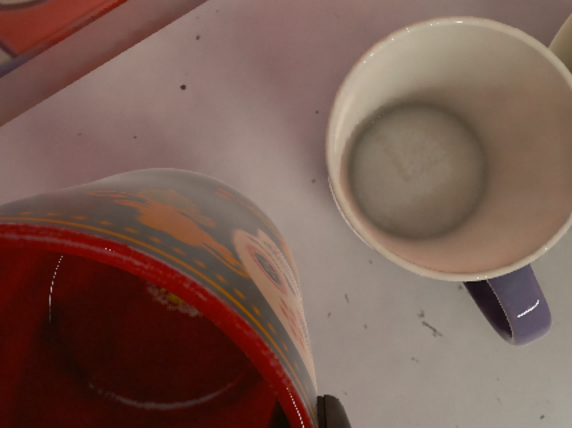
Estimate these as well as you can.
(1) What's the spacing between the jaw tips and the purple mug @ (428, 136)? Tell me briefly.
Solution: roughly 6.6 in
